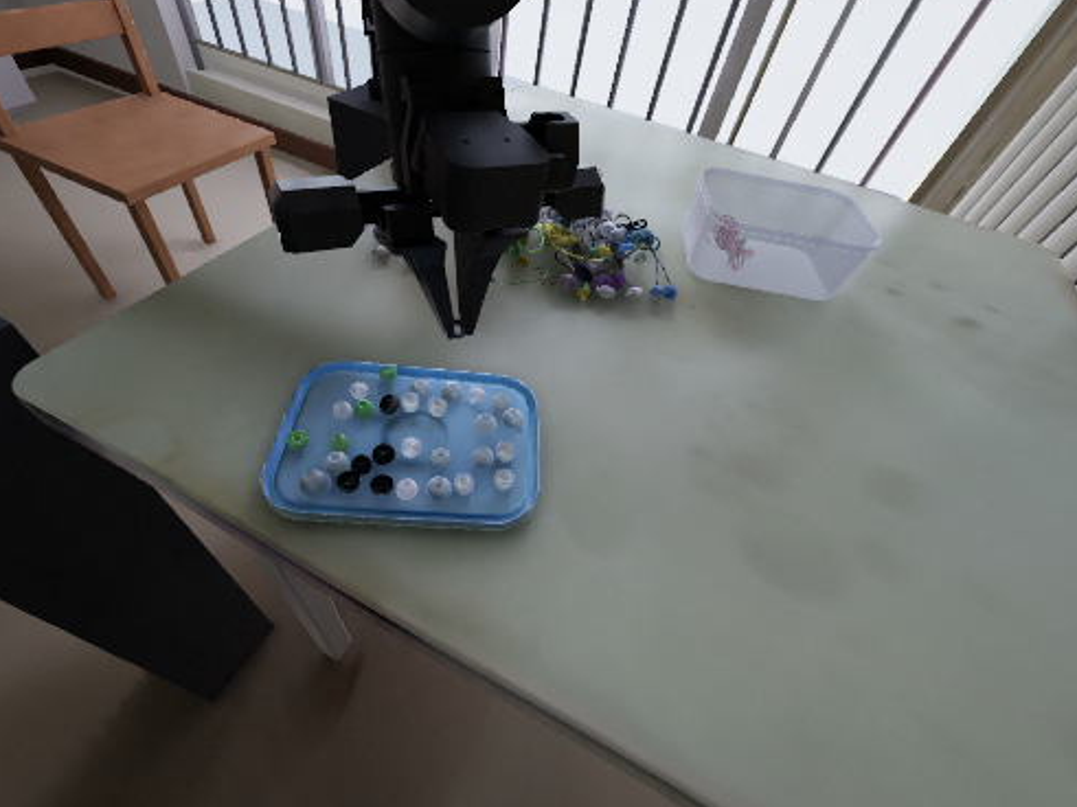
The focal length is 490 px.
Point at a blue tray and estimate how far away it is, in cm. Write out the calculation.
Pixel: (485, 516)
Edges: (274, 438), (539, 452)
Apparent size = √((539 - 274)² + (452 - 438)²) = 265 px
Actual size ≈ 17.2 cm
Depth = focal length × actual size / apparent size = 490 × 17.2 / 265 = 31.8 cm
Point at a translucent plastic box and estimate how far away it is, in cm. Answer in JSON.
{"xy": [768, 233], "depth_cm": 44.5}
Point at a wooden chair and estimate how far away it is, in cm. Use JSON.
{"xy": [156, 152], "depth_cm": 113.0}
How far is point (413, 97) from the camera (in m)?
0.225
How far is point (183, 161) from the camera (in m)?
1.120
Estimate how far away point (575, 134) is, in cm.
22.4
